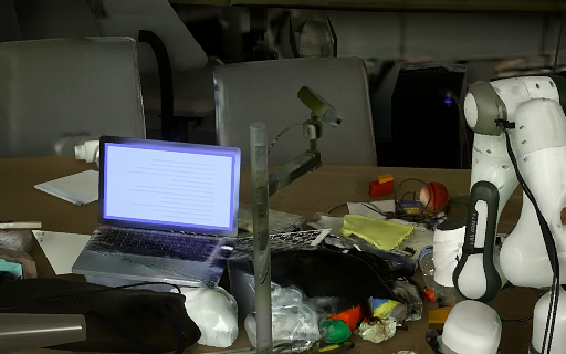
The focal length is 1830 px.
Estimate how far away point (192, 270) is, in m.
4.214
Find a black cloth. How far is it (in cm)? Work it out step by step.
Position in the image: (356, 281)
Edges: (329, 312), (345, 253)
Span in pixels = sqrt((345 - 329)^2 + (312 - 253)^2) = 61 px
Physical span: about 14.2 cm
Depth = focal length * physical span / span in pixels = 1830 * 14.2 / 61 = 426.0 cm
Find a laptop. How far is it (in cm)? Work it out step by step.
Position in the image: (158, 180)
Edges: (98, 204), (238, 219)
Span in pixels = sqrt((238 - 98)^2 + (219 - 204)^2) = 141 px
Physical span: about 34.5 cm
Depth = focal length * physical span / span in pixels = 1830 * 34.5 / 141 = 447.8 cm
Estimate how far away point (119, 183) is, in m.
4.379
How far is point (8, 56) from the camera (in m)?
5.122
